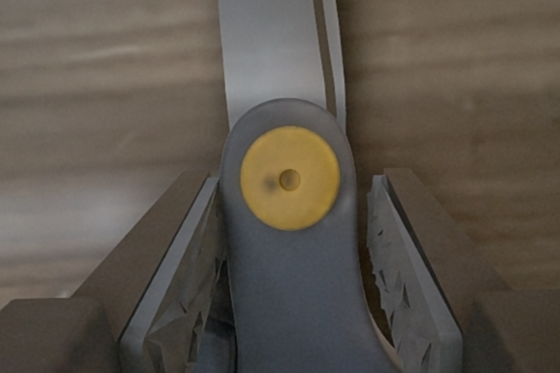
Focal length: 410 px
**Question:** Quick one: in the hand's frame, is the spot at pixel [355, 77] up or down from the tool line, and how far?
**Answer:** The up/down move of the end effector in its own frame that lines it up with the spot at pixel [355, 77] is 0.020 meters up.

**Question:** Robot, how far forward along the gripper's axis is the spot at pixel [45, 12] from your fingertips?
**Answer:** Roughly 0.020 meters.

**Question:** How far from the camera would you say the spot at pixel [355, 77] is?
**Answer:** The camera is 0.080 meters from the spot at pixel [355, 77].

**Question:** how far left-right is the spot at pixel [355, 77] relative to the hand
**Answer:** That's 0.011 meters to the right.

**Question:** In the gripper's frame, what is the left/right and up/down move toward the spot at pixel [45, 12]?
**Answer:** The alignment correction needed for the spot at pixel [45, 12] in the end effector's frame is 0.046 meters to the left and 0.031 meters up.

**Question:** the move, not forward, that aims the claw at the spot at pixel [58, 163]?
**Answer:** 0.047 meters to the left and 0.005 meters up should do it.

